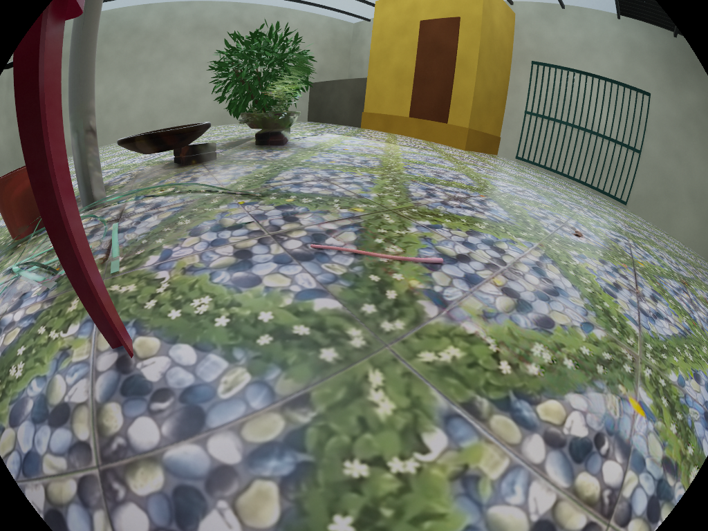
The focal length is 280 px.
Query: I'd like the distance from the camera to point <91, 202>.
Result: 25.6 inches
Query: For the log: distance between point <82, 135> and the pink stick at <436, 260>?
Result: 45.3 inches
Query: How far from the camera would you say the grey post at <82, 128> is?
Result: 20.3 inches
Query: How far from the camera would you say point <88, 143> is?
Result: 22.1 inches
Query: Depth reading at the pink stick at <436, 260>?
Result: 21.1 inches
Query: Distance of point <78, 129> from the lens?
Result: 20.0 inches
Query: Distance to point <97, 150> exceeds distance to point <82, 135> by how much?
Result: 3.5 inches
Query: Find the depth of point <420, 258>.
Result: 21.0 inches
